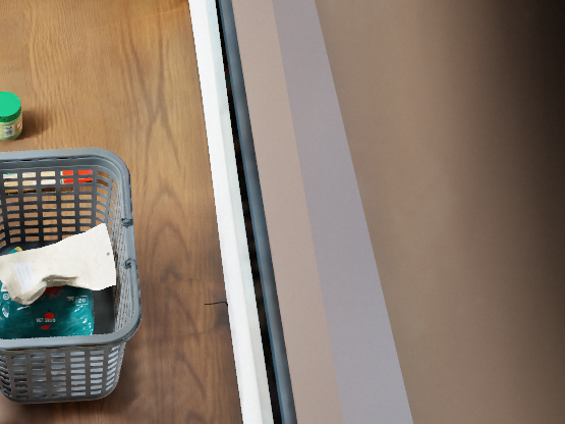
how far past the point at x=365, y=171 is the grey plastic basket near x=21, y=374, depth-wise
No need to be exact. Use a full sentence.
Along the depth axis, the grey plastic basket near x=21, y=374 lies beyond the point at x=365, y=171 by 4 feet.
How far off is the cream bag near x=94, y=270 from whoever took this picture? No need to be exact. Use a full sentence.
Measured from the camera, the cream bag near x=94, y=270 is 14 feet away.
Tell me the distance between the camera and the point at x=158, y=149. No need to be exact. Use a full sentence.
Seen from the camera, the point at x=158, y=149 lies at a depth of 15 feet.
